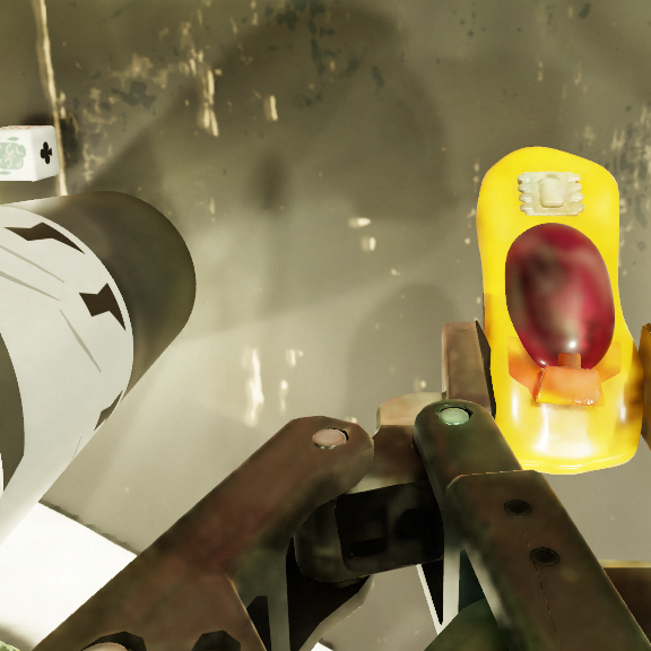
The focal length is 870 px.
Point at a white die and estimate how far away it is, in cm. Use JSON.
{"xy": [11, 146], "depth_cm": 26.9}
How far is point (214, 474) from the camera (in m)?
0.313
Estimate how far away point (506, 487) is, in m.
0.103
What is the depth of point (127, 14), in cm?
26.8
